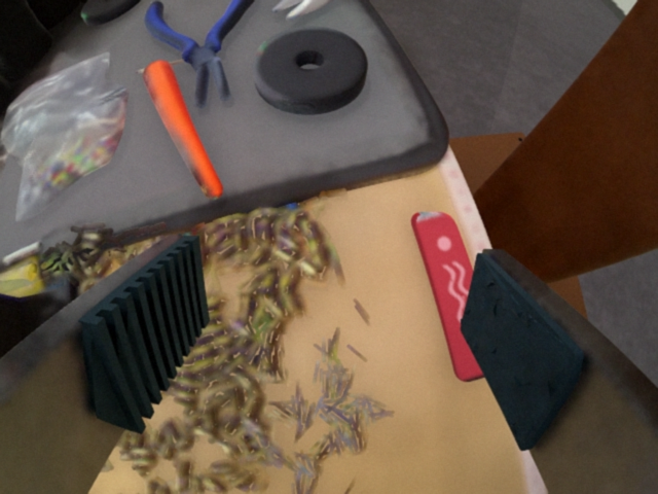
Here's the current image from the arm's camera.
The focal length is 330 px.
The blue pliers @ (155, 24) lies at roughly 16.3 cm from the camera.
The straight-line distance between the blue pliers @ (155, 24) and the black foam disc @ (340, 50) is 13.0 cm.
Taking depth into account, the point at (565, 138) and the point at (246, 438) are 29.2 cm apart.
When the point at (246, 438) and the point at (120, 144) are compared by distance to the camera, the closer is the point at (246, 438).
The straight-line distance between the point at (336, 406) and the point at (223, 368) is 5.1 cm.
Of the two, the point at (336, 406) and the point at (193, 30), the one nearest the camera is the point at (336, 406).
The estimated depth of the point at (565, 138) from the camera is 20.2 cm.
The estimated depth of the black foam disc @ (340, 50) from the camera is 15.7 cm.
